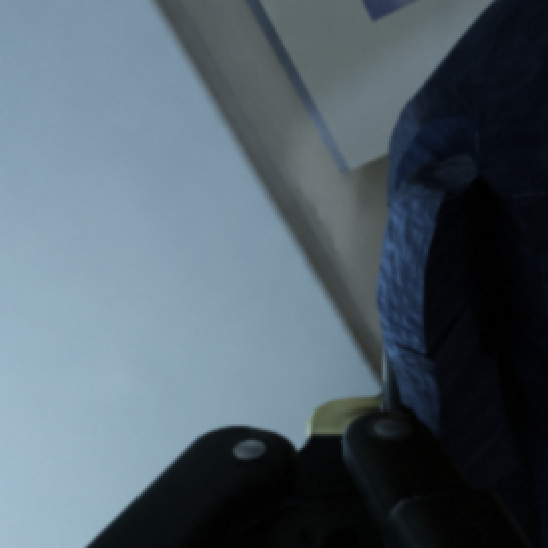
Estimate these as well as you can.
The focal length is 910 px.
Query: depth from camera for the spot at (322, 294)
Use centimetres. Round it.
Result: It's roughly 21cm from the lens.
Query: What is the distance between the camera and the spot at (428, 326) (centimetres)? Round it.
Result: Approximately 12cm.
Query: how far away is the spot at (189, 143) from the camera in this shot
Use centimetres. Round it.
Result: 20cm or so.
Query: Which lies at a shorter distance from the camera: the spot at (75, 53) or the spot at (480, 474)?
Result: The nearer one is the spot at (480, 474).
Query: Estimate the distance that separates the spot at (480, 474) and the spot at (284, 316). Use centimetres. Round it.
Result: It's about 9cm.
